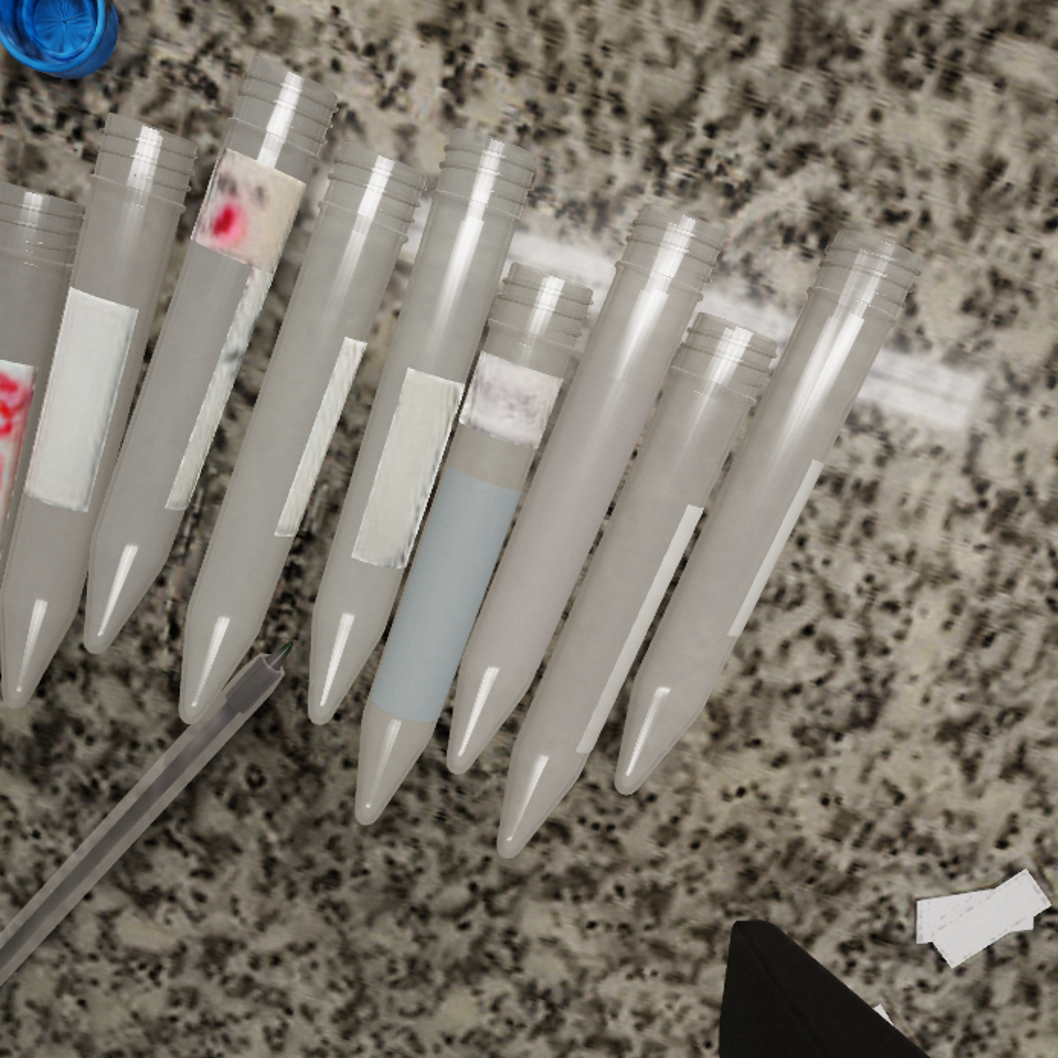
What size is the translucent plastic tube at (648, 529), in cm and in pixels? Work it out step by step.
Real size ~ 11.8 cm
Endpoints: (503, 858), (740, 324)
Apparent size = sqrt((740 - 503)**2 + (858 - 324)**2) = 584 px
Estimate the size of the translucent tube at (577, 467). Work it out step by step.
Real size ~ 11.7 cm
Endpoints: (448, 766), (687, 214)
Apparent size = sqrt((687 - 448)**2 + (766 - 214)**2) = 602 px
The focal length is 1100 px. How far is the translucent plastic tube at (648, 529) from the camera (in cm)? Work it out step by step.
Depth = focal length * real size / apparent size = 1100 * 11.8 / 584 = 22.2 cm
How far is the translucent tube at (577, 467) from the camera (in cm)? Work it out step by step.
Depth = focal length * real size / apparent size = 1100 * 11.7 / 602 = 21.4 cm
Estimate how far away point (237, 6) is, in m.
0.204
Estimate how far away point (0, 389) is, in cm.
20.6
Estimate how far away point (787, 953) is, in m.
0.081
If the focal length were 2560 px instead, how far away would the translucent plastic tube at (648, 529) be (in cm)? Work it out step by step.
Depth = focal length * real size / apparent size = 2560 * 11.8 / 584 = 51.7 cm
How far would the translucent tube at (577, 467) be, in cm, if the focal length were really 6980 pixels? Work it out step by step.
Depth = focal length * real size / apparent size = 6980 * 11.7 / 602 = 135.7 cm
